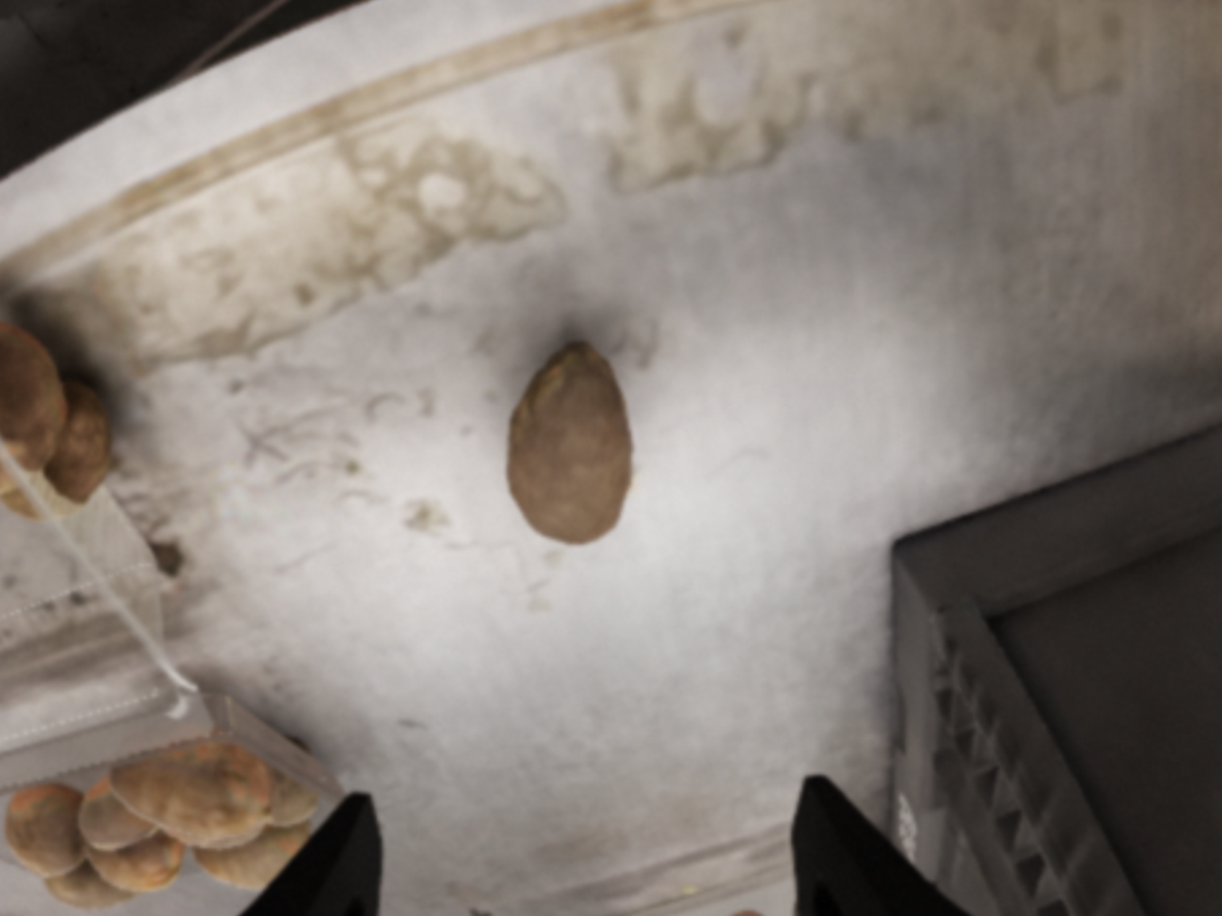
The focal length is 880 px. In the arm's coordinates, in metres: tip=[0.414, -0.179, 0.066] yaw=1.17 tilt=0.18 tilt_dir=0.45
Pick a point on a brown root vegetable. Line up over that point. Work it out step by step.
Brown root vegetable: pixel (570, 434)
Spot straight below the gripper: (508, 352)
Error right in the image ≈ 0.013 m
Error up in the image ≈ -0.005 m
Image right, in the arm's axes = (cos(yaw), sin(yaw)) = (cos(1.17), sin(1.17)) = (0.390, 0.921)
Image up, in the arm's axes = (-sin(yaw), cos(yaw)) = (-0.921, 0.390)
Move = error right × image right + error up × image up = 0.013 × (0.390, 0.921) + (-0.005) × (-0.921, 0.390) = (0.010, 0.010) m
Target = tip + move = (0.414, -0.179) + (0.010, 0.010) = (0.424, -0.169) m
Length of the move = √(0.010² + 0.010²) = 0.014 m
Lined up before the move (within 0.02 m)? 0.014 < 0.02, so yes
